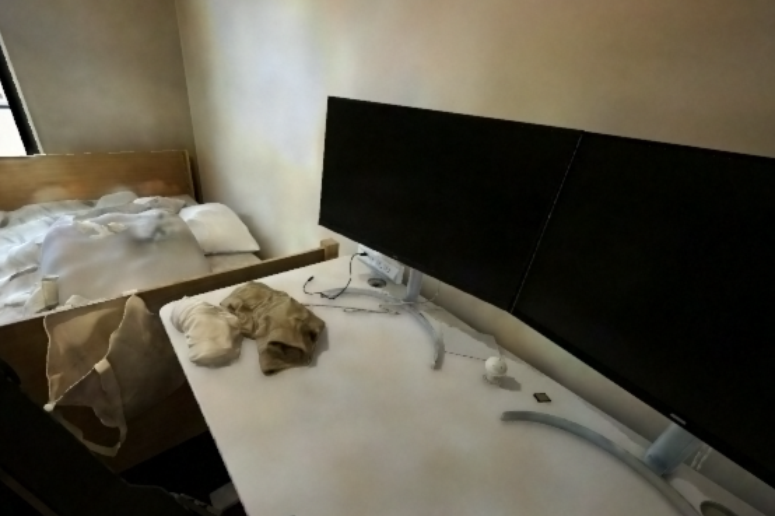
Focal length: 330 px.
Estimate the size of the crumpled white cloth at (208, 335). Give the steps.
Physical span ≈ 19.9 cm
Endpoints: (170, 322), (240, 346)
Apparent span = √((240 − 170)² + (346 − 322)²) = 74 px
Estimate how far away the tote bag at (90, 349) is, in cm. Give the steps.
Physical span ≈ 38.3 cm
Endpoints: (52, 313), (152, 406)
Apparent span = √((152 − 52)² + (406 − 313)²) = 137 px
Depth = focal length × physical span ÷ apparent span = 330 × 38.3 ÷ 137 = 92.3 cm
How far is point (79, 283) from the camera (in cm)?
131.9
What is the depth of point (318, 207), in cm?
155.2
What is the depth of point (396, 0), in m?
0.948
